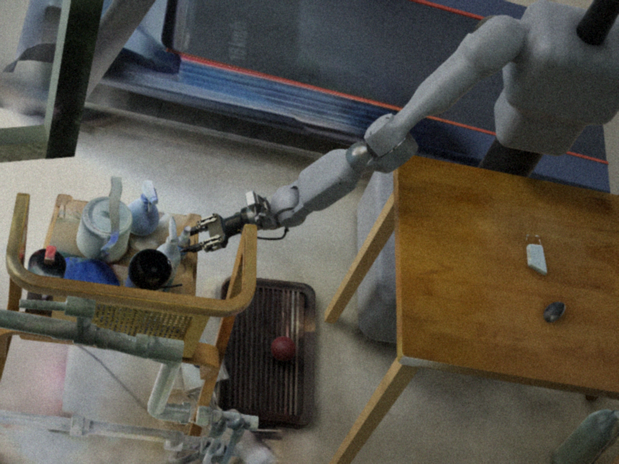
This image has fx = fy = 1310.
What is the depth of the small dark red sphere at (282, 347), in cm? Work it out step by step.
Real size ≈ 7.0 cm
Endpoints: (274, 339), (292, 357)
Size in the image = √((292 - 274)² + (357 - 339)²) = 25 px
Distance = focal length × real size / size in the image = 1310 × 7.0 / 25 = 366.8 cm
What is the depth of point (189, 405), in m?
3.076
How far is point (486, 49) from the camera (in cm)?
301.2
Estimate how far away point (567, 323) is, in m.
3.113
